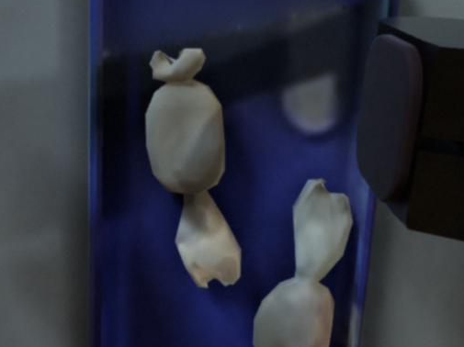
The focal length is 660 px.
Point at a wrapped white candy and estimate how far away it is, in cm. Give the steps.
Pixel: (181, 148)
Endpoints: (175, 59), (205, 287)
Span in the image = sqrt((205 - 175)^2 + (287 - 59)^2) = 230 px
True span ≈ 6.2 cm
Distance from the camera = focal length * true span / span in the image = 660 * 6.2 / 230 = 17.8 cm
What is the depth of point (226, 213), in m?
0.186
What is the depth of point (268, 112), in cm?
18.0
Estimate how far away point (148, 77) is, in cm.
17.6
